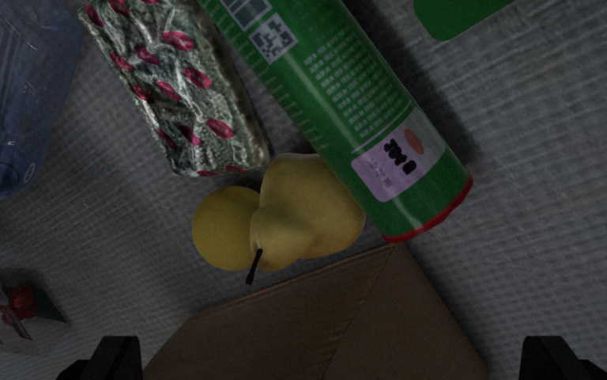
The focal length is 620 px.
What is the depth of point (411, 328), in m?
0.432
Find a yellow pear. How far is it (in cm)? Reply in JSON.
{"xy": [296, 184], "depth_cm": 39.6}
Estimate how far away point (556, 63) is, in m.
0.339
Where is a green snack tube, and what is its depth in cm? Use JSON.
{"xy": [292, 56], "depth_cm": 33.4}
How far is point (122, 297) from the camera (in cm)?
68.0
